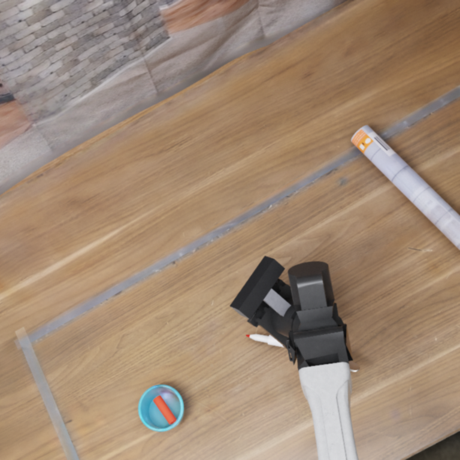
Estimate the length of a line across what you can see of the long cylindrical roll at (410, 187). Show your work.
True size ≈ 3.8 cm
Edges: (404, 194), (421, 177)
Size in the image = sqrt((421 - 404)^2 + (194 - 177)^2) = 24 px
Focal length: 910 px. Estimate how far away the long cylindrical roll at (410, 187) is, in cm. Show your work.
Depth = focal length * true size / size in the image = 910 * 3.8 / 24 = 144.1 cm
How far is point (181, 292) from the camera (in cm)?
154.6
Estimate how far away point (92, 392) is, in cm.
152.8
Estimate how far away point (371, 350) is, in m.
1.45
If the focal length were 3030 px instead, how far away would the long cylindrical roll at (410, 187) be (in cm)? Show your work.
Depth = focal length * true size / size in the image = 3030 * 3.8 / 24 = 479.8 cm
